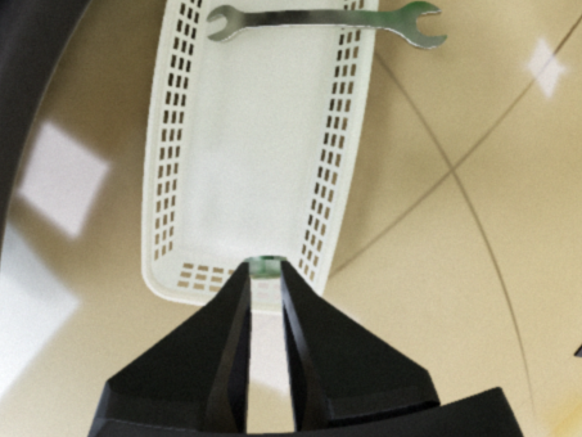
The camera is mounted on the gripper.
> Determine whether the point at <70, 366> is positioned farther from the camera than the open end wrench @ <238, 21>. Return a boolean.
true
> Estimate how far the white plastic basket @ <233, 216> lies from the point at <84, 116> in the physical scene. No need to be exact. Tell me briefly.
Roughly 15 centimeters in a straight line.
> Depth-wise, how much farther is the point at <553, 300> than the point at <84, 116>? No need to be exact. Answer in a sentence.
My estimate is 14 centimeters.
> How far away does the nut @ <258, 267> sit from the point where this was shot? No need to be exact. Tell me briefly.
11 centimeters, roughly.
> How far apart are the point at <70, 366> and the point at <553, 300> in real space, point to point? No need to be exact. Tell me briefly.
Around 68 centimeters.
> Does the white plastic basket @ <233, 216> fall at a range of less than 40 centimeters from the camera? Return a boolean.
true
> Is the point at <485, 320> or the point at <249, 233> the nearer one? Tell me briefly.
Closer: the point at <249, 233>
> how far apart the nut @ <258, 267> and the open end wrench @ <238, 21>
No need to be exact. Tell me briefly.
About 17 centimeters, straight-line.
